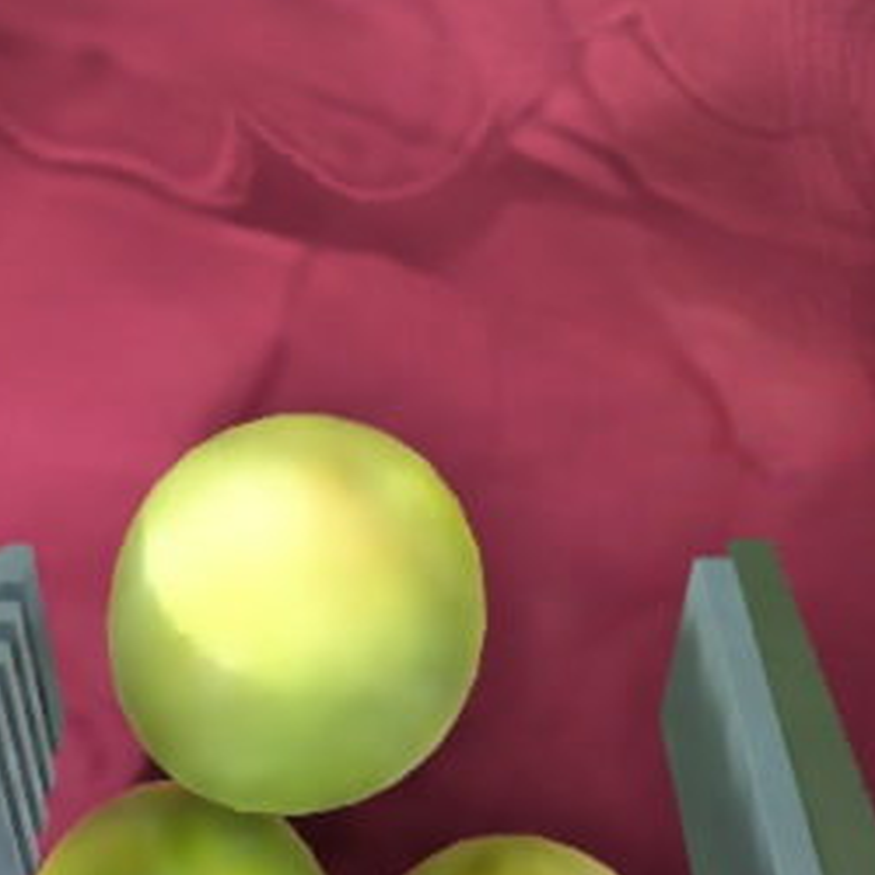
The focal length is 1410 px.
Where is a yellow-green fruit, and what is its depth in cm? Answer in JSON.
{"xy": [295, 659], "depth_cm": 11.4}
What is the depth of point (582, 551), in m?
0.155
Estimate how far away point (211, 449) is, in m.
0.125
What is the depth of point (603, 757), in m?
0.154
